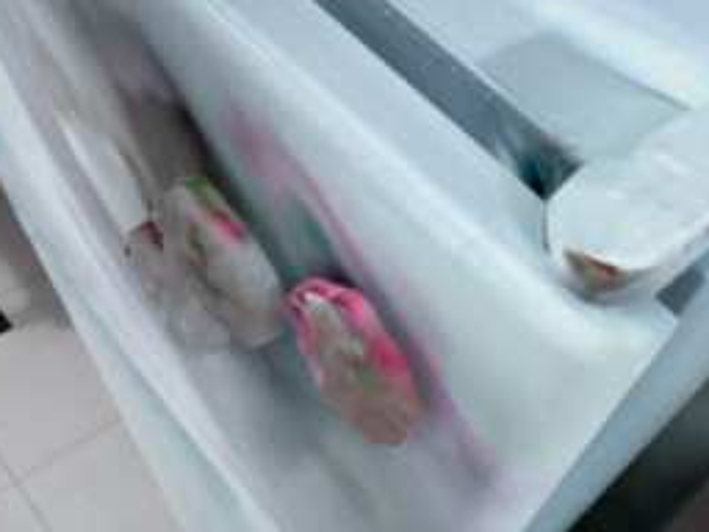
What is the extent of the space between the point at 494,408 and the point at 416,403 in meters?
0.030

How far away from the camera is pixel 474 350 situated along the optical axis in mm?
173

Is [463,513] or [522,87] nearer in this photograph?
[522,87]

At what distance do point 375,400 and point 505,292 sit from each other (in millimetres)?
73

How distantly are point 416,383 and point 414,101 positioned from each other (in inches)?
3.35

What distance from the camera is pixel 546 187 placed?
193 millimetres

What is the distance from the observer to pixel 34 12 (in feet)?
1.094

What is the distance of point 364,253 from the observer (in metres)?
0.195

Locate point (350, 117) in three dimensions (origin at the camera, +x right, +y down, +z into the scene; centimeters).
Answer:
(0.1, -3.7, 17.9)

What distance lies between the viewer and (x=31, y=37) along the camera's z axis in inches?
14.17

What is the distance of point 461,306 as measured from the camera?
0.168 meters

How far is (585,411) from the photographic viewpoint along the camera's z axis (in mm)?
159

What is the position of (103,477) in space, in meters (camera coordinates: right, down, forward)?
(-0.614, 0.555, 1.878)

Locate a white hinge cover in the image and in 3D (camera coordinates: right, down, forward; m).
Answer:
[668, 209], at (0.076, -0.014, 0.152)

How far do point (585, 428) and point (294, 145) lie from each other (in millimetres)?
110

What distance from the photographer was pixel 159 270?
12.64 inches
